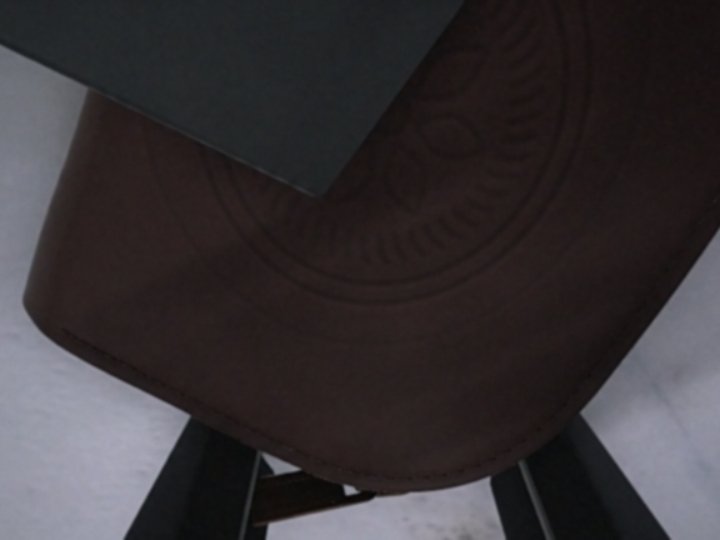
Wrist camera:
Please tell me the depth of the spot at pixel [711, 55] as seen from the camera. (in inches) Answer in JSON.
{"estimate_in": 3.0}
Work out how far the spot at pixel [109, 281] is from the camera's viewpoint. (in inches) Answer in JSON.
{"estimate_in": 3.4}
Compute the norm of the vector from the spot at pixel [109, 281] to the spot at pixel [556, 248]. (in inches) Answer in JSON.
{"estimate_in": 2.4}
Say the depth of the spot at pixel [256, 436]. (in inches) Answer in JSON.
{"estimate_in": 3.8}
